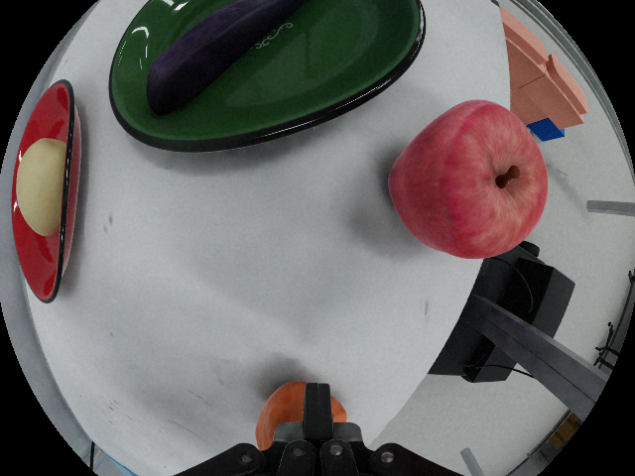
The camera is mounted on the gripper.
Judging from the image, how far is the purple eggplant located at (x=228, y=40) from the red apple located at (x=490, y=172)? (Unit: cm) Number only. -> 14.7
Judging from the image, how far is the spot at (x=253, y=423) from the spot at (x=326, y=439)? (Unit: cm) Number only. -> 13.6
Judging from the image, how far is the spot at (x=444, y=268) from the spot at (x=414, y=350)? (Unit: cm) Number only. -> 6.3
Judging from the image, how far is the spot at (x=183, y=271) from the spot at (x=389, y=287)? (Unit: cm) Number only. -> 13.2
Could you check which is nearer to the camera, the spot at (x=159, y=193) or the purple eggplant located at (x=228, y=40)? -> purple eggplant located at (x=228, y=40)
How far away does the red apple located at (x=490, y=172) sit from the point where this was shot? (Unit: cm) Number only. -> 6.1
Answer this for the image: the spot at (x=183, y=271) closer to the camera than the spot at (x=326, y=439)? Write 1 for yes and 0 for no. -> 0
Range to the spot at (x=253, y=423)? (Unit: cm) Number only. -> 14.6
